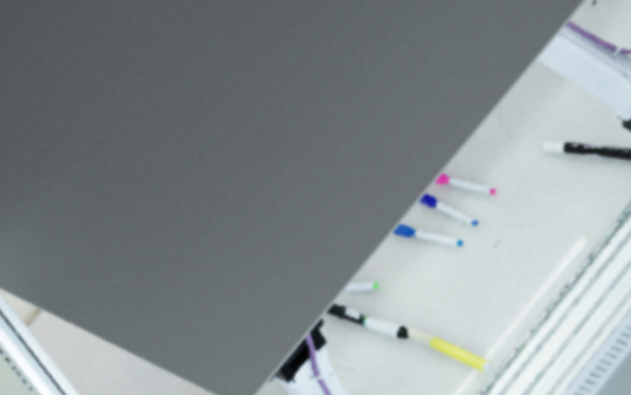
[request] Is the distance from the camera to pixel (x=34, y=62) smaller than the distance from the camera to the yellow pen near (x=466, y=358)? Return a boolean.
[reply] true
[request] How much further away from here is the black pen near (x=615, y=154) than pixel (x=141, y=110)?
[reply] roughly 1.14 metres
[request] Could you tell me how far apart pixel (x=132, y=67) and the yellow pen near (x=466, y=358) really are?
[reply] roughly 1.08 metres
[request] Compare pixel (x=561, y=223) with pixel (x=503, y=54): which one is closer to the camera?
[reply] pixel (x=503, y=54)
